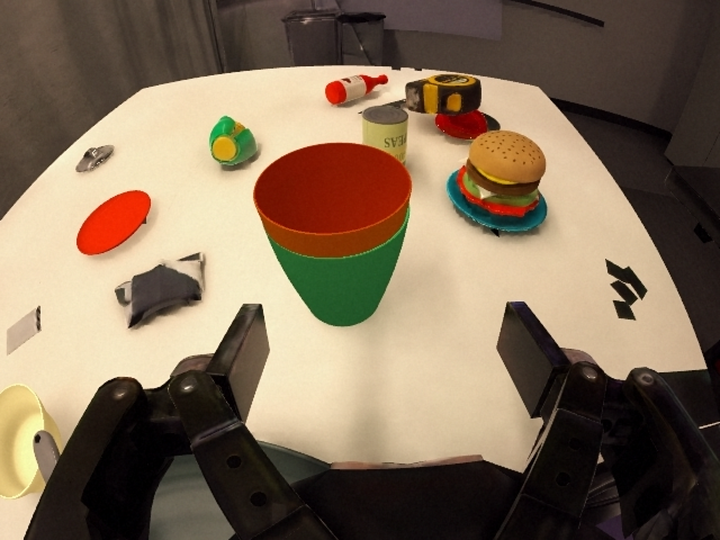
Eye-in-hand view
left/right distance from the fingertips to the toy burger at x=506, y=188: Right by 11.0 cm
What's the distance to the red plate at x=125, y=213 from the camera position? 29.6 cm
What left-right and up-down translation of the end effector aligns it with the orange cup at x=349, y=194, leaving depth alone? Left by 1.6 cm and up by 2.2 cm
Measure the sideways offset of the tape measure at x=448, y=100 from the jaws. Right by 9.0 cm
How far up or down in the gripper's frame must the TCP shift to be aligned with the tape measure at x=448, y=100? Up by 9.5 cm
